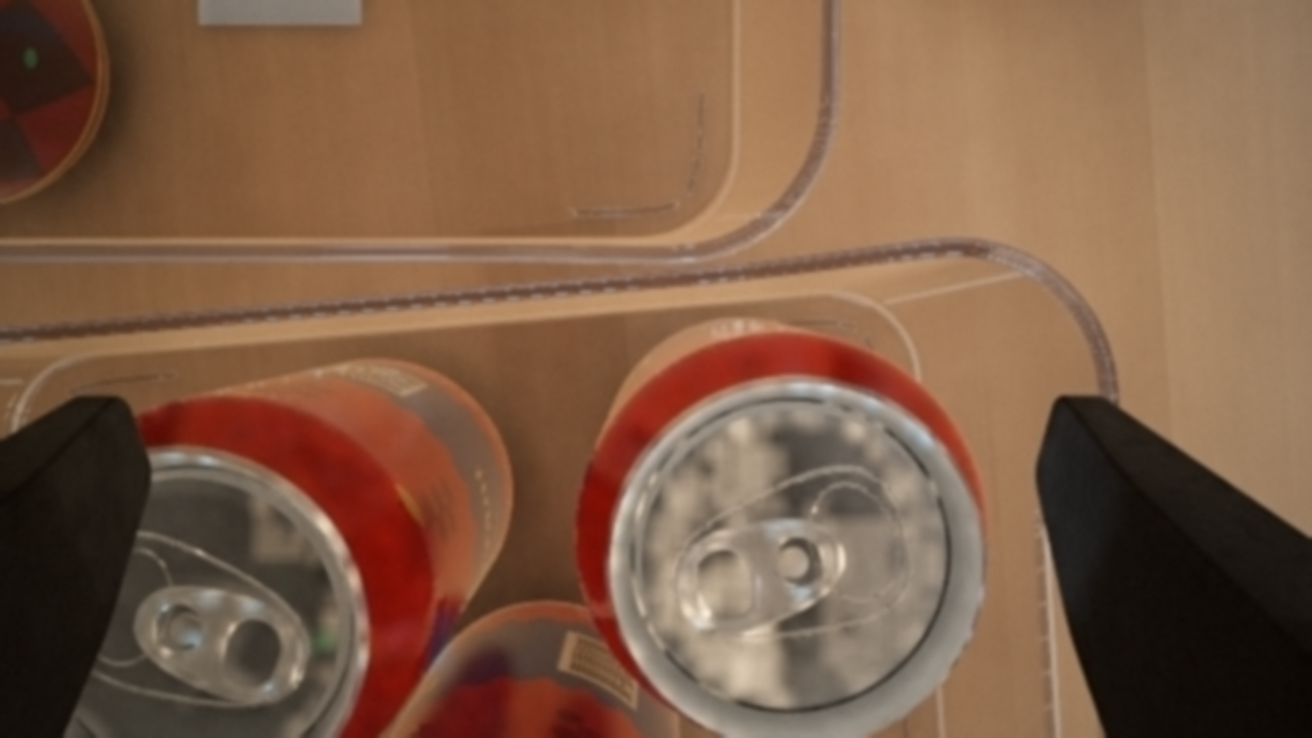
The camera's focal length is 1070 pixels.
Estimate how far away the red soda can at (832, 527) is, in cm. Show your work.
True size ≈ 6.1 cm
Edge pixels: (576, 527), (987, 527)
Apparent size = 987 - 576 = 411 px
Depth = focal length · true size / apparent size = 1070 · 6.1 / 411 = 15.9 cm
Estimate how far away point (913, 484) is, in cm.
15.5
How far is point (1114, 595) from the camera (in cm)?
8.1
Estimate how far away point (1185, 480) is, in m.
0.078
